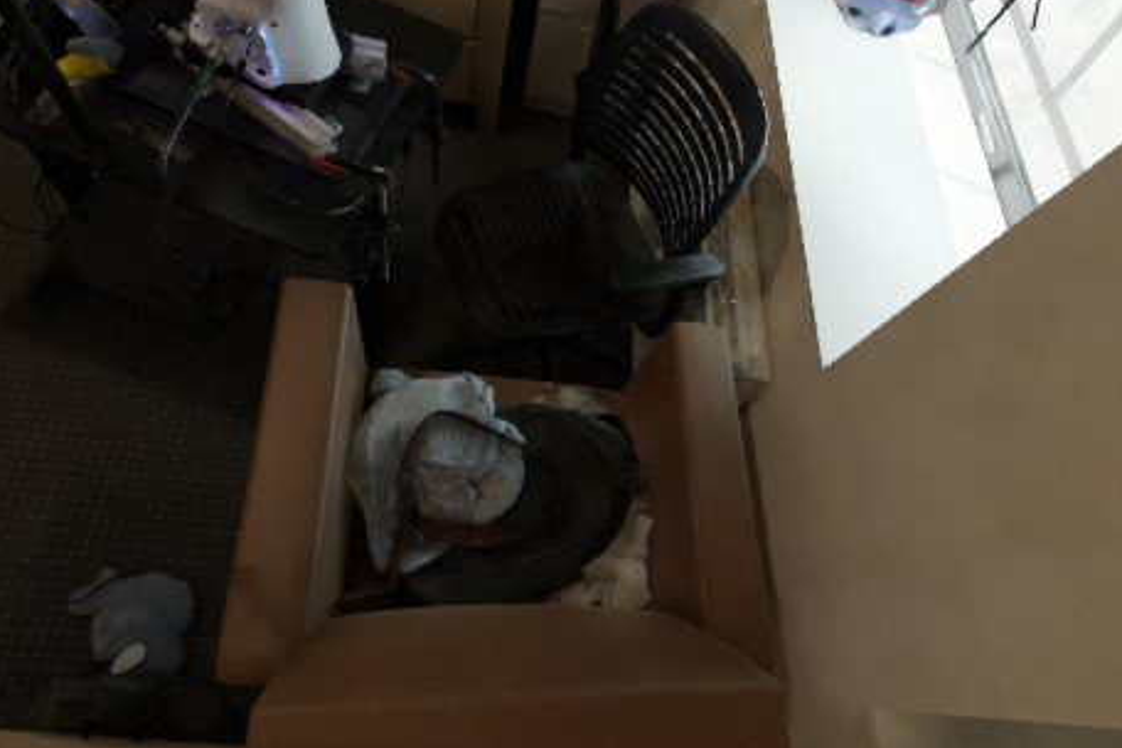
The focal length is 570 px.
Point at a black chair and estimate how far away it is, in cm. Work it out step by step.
Location: (537, 269)
Edges: (506, 349), (720, 35)
Size in the image = √((720 - 506)² + (349 - 35)²) = 380 px
Physical size ≈ 86.1 cm
Distance = focal length · physical size / size in the image = 570 · 86.1 / 380 = 129.2 cm
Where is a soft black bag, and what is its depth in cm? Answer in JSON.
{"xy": [591, 446], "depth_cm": 102.4}
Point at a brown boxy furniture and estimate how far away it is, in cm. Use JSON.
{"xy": [345, 709], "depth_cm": 57.4}
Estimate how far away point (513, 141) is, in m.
2.048
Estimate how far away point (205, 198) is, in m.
0.885
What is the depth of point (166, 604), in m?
1.295
